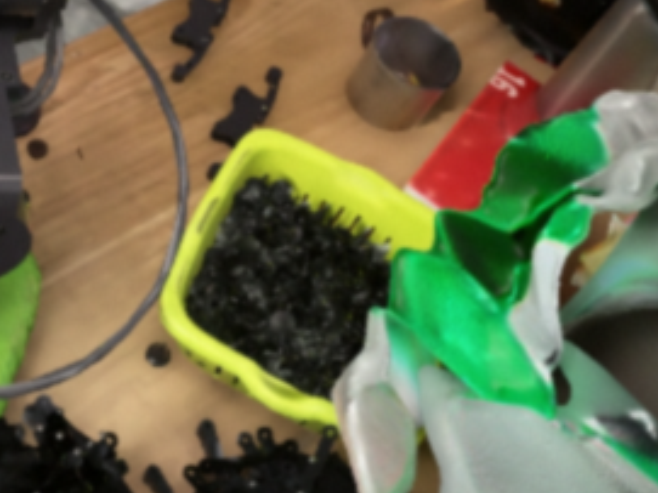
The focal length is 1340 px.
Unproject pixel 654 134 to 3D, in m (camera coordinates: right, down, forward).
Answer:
(0.170, -0.059, 0.736)

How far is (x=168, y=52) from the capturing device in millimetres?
952

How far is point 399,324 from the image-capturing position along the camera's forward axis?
0.701 meters

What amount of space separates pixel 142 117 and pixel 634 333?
0.371 meters

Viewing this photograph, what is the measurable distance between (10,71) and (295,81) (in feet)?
1.534

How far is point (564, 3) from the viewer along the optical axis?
1.049 m

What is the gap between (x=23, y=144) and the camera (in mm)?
865

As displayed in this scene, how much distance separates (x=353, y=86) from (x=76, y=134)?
21.2 cm

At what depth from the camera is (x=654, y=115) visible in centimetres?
73.0

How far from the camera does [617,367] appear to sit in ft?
3.130

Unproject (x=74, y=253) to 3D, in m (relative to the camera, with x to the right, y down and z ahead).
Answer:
(-0.160, 0.005, 0.837)

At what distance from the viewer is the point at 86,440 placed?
74.4cm

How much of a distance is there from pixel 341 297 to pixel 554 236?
7.98 inches

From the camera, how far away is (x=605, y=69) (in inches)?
38.64

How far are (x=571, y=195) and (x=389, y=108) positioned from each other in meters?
0.262

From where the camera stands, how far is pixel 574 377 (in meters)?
0.742

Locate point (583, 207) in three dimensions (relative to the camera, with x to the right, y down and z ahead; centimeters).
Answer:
(12.8, -2.0, 70.3)
